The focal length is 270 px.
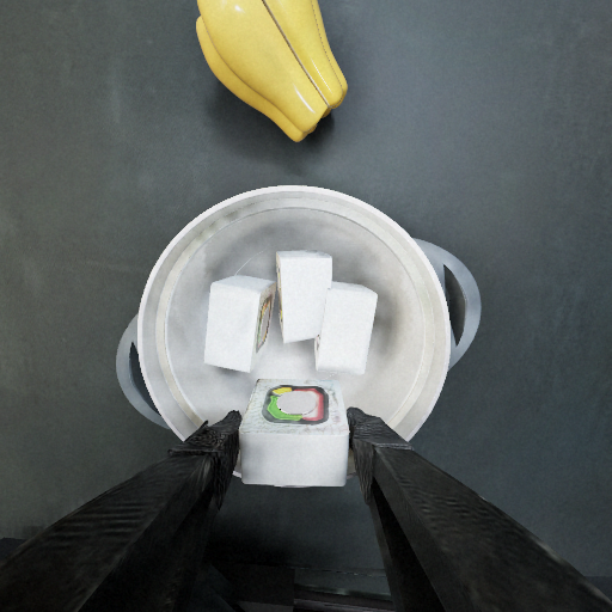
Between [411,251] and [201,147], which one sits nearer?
[411,251]

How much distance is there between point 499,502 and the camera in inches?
7.20

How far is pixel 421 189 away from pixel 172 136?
134mm

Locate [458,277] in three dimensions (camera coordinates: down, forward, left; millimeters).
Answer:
(-11, 106, -60)

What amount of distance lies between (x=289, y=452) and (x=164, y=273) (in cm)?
7.9

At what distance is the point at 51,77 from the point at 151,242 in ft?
0.299

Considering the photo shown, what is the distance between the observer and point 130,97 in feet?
0.453

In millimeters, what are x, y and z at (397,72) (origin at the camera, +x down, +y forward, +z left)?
(-117, 135, -46)

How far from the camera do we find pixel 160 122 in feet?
0.460

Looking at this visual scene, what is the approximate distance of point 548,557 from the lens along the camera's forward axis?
44 millimetres

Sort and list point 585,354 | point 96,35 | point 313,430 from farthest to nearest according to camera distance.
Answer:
point 585,354, point 96,35, point 313,430

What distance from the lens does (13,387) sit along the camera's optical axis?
0.169 metres

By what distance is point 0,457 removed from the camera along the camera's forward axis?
0.585ft

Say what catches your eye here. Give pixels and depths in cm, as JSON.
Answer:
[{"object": "yellow toy bell pepper", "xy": [258, 78], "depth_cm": 10.5}, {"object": "white rectangular block", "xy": [303, 424], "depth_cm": 9.7}]

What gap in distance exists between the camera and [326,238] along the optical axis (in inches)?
5.76

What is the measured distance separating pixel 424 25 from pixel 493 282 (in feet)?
0.441

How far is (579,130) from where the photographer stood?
0.459ft
